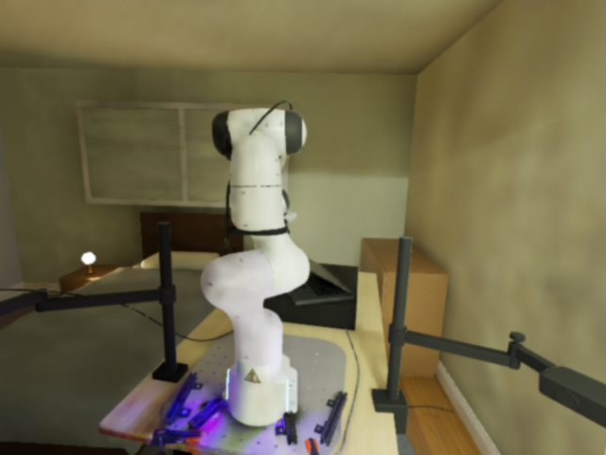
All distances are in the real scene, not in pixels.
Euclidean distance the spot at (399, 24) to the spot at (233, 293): 7 ft.
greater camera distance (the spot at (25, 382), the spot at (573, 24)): The spot at (25, 382).
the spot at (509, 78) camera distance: 5 ft.
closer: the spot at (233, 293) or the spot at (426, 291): The spot at (233, 293).
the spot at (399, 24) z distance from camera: 7 ft.
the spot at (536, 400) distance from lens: 5 ft.
